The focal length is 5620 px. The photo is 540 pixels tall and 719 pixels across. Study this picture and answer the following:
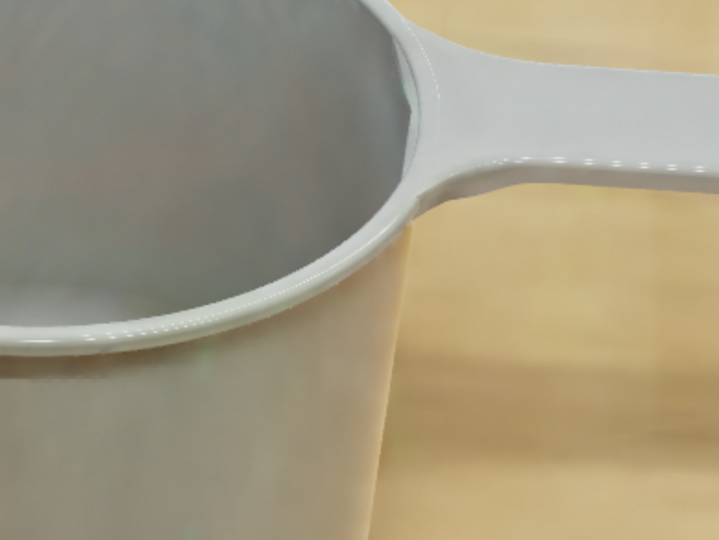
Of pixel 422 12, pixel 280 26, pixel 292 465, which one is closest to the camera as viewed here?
pixel 292 465

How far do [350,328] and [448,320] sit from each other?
0.083m

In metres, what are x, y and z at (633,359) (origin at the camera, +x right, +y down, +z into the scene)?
(0.032, 0.010, 0.657)

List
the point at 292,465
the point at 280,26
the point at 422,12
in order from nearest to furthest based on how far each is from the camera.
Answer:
the point at 292,465, the point at 280,26, the point at 422,12

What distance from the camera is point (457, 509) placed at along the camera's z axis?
63.3 cm

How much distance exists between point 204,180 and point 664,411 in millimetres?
60

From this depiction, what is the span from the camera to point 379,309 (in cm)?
58.6

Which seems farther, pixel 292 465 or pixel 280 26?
pixel 280 26

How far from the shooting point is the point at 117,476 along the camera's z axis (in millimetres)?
570

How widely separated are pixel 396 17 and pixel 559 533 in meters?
0.064

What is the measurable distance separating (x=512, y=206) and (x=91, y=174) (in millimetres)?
64

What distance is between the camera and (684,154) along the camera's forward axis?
0.589m

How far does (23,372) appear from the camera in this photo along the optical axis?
56.0 cm

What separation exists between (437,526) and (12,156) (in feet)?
0.211

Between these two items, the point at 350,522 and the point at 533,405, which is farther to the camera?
the point at 533,405

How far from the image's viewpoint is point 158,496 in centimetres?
57.4

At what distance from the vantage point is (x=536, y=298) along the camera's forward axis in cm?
66.7

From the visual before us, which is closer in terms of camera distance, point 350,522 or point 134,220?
point 350,522

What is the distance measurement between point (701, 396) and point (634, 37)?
0.076 m

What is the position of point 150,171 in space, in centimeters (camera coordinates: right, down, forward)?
(-2.4, -1.1, 63.9)

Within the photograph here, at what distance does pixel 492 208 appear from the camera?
2.236 ft

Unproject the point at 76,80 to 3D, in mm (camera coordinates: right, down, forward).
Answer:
(-32, -21, 635)

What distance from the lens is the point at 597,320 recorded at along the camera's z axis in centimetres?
66.3
